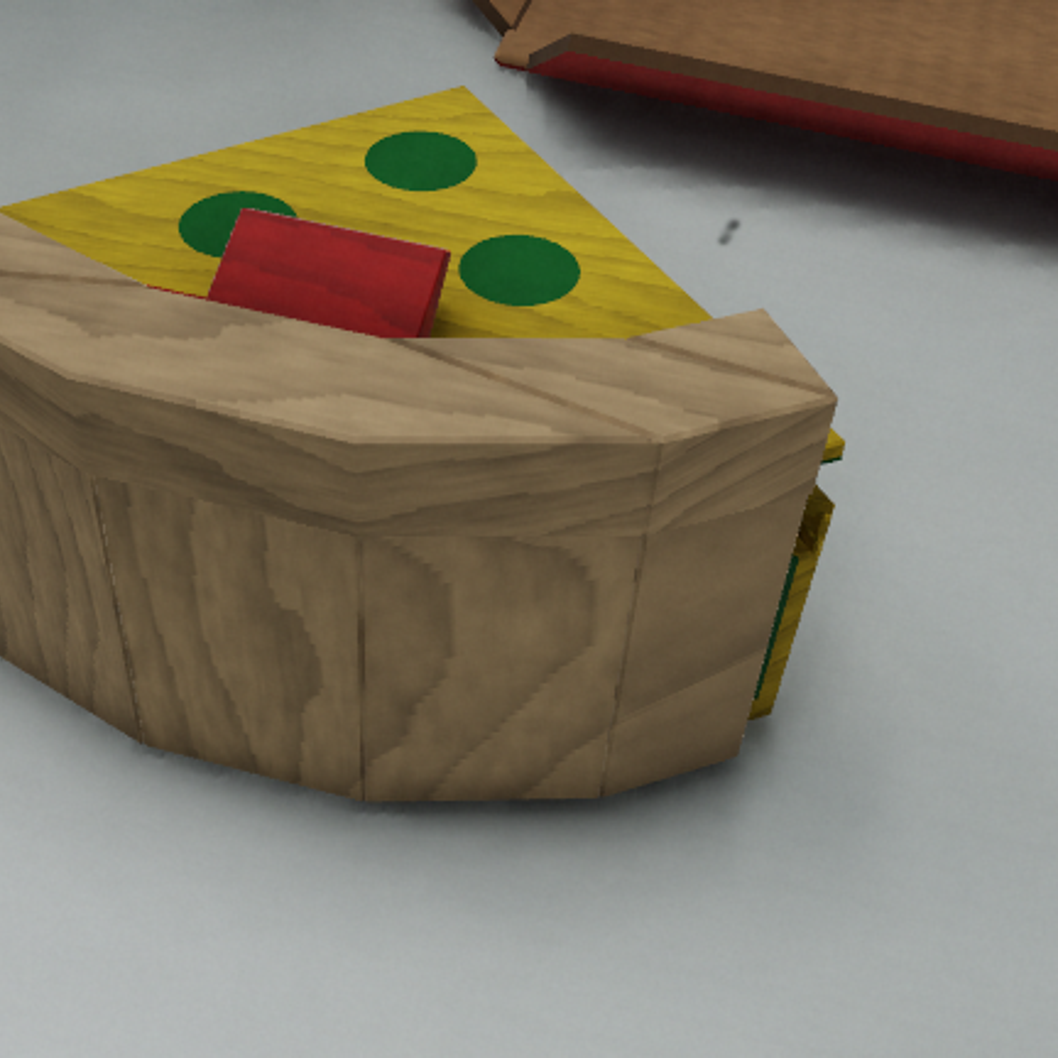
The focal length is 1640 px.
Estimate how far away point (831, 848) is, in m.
0.163
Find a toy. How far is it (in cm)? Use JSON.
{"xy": [637, 540], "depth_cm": 13.5}
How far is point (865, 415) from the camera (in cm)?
20.7
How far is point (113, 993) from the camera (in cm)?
14.8
